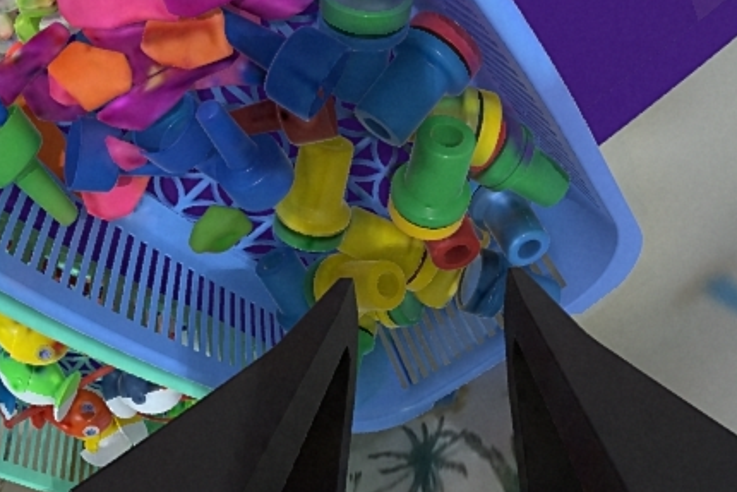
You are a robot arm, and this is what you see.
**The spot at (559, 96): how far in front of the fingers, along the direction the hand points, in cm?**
The spot at (559, 96) is 2.7 cm ahead.

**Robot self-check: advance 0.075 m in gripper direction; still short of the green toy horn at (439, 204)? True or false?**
False.

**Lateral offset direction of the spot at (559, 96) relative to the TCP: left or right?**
It's right for the spot at (559, 96).

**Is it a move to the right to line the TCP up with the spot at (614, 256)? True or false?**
True.

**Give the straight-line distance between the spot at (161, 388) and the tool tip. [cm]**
The spot at (161, 388) is 13.6 cm away.

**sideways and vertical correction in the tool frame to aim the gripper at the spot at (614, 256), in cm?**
Move the gripper 6.1 cm to the right and 2.9 cm down.

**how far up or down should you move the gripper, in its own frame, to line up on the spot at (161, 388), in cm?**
The gripper's vertical error to the spot at (161, 388), expressed in its own frame, is 8.3 cm down.

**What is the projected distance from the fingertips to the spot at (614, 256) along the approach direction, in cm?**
The spot at (614, 256) is 4.7 cm ahead.

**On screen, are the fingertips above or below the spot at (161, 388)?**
The fingertips appear above the spot at (161, 388) in the photo.

